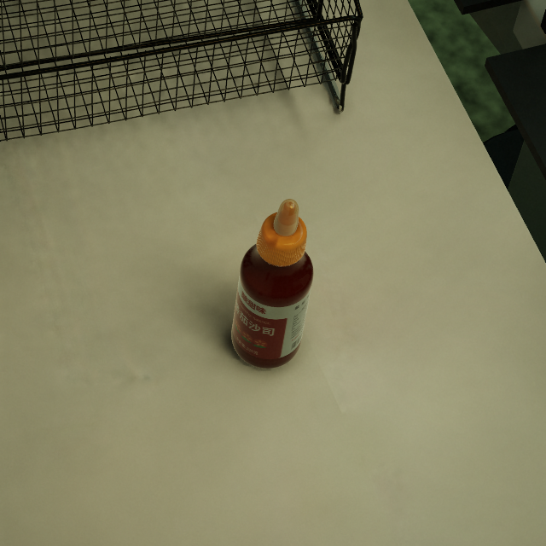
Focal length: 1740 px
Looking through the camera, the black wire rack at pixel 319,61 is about 130cm away.
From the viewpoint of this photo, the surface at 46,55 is 138cm away.
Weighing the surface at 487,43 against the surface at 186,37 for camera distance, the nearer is the surface at 186,37.
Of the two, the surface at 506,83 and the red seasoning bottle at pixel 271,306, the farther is the surface at 506,83.
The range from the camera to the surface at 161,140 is 134cm.
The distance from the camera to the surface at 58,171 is 132cm.
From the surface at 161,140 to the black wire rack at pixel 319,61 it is 14cm.
